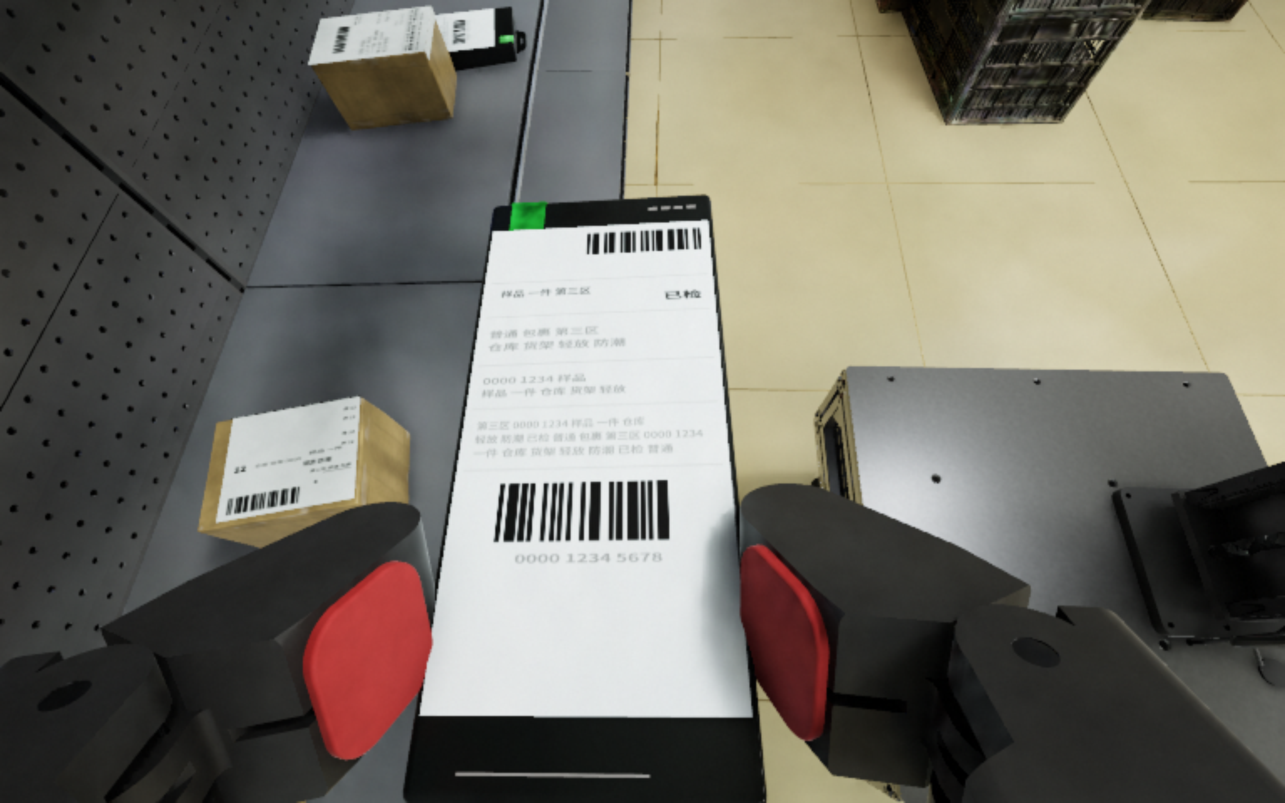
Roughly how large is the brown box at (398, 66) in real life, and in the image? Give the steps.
Physical size ≈ 15.4 cm
Opposite edges: (318, 76), (451, 61)
Size in pixels = √((451 − 318)² + (76 − 61)²) = 134 px
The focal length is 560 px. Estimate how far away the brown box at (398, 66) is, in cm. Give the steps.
Depth = focal length × physical size ÷ size in pixels = 560 × 15.4 ÷ 134 = 64.4 cm
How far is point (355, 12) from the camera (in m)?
0.811
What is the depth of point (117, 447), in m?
0.475
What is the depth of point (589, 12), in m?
1.533
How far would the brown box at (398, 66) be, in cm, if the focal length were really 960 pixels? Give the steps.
Depth = focal length × physical size ÷ size in pixels = 960 × 15.4 ÷ 134 = 110.3 cm
